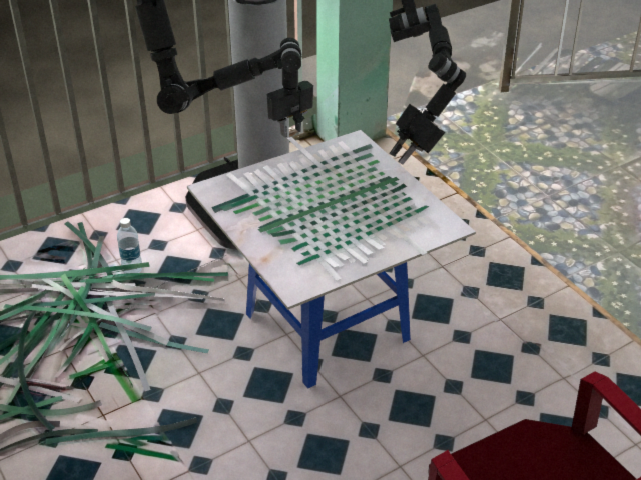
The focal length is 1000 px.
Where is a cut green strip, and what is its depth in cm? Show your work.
Location: (139, 432)
Edges: (45, 443), (197, 422)
Span in pixels = √((197 - 45)² + (443 - 422)²) = 153 px
Actual span ≈ 41.6 cm
Distance = focal length × actual span / span in pixels = 1000 × 41.6 / 153 = 271.9 cm
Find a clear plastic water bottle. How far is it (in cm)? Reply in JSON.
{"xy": [128, 253], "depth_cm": 323.4}
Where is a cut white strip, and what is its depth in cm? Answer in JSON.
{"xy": [128, 342], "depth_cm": 304.7}
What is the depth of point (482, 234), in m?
3.552
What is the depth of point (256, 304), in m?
3.225
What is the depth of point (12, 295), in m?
3.206
